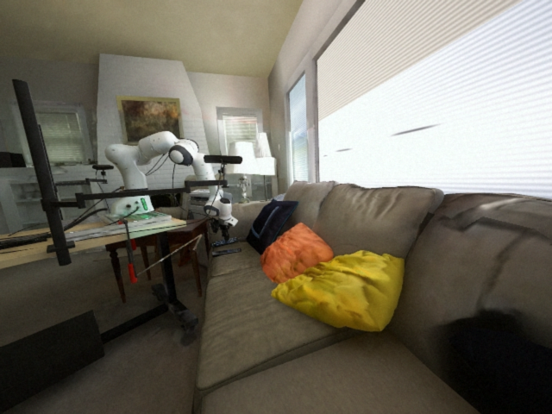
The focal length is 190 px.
the yellow pillow at (374, 298) distance to camera (cm) = 49.6
camera-to-navy blue pillow at (272, 211) distance (cm) = 125.8
distance camera to the point at (127, 154) (cm) = 102.1
the yellow pillow at (374, 298) distance from the sofa at (273, 328) (cm) = 30.2
straight-line distance the navy blue pillow at (272, 211) to the point at (304, 327) (cm) = 77.6
